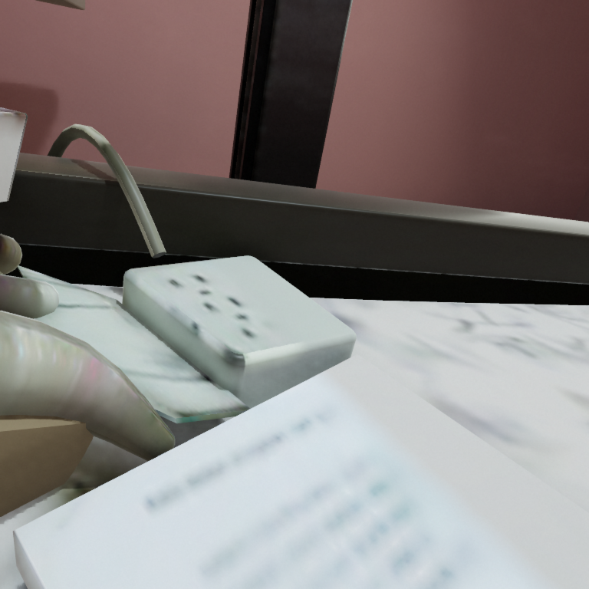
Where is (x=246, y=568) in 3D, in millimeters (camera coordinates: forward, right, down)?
(101, -10, 58)

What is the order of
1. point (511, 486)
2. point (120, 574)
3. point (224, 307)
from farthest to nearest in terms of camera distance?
point (224, 307)
point (511, 486)
point (120, 574)

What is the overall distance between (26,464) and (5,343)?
0.106ft

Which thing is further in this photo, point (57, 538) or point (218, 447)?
point (218, 447)

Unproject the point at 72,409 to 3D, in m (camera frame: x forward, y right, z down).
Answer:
(0.122, -0.057, 0.029)

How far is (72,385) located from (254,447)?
5.1 cm

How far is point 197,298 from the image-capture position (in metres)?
0.192

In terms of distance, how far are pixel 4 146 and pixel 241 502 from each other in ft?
0.486

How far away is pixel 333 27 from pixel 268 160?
0.189 m

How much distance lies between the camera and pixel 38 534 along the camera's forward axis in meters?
0.098

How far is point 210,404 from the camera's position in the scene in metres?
0.156

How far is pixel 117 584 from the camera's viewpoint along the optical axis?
0.303 feet

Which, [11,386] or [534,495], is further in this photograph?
[534,495]

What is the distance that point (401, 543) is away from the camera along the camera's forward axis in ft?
0.380

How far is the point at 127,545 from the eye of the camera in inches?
3.93

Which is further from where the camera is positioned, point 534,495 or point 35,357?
point 534,495

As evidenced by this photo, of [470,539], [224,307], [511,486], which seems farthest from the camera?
[224,307]

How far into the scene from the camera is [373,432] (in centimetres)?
15.0

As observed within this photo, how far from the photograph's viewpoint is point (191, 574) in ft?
0.320

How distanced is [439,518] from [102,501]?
0.278ft

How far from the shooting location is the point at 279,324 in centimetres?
18.9

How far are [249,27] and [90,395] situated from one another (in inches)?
26.13

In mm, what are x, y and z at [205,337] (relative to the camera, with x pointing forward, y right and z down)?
(170, -32, 16)
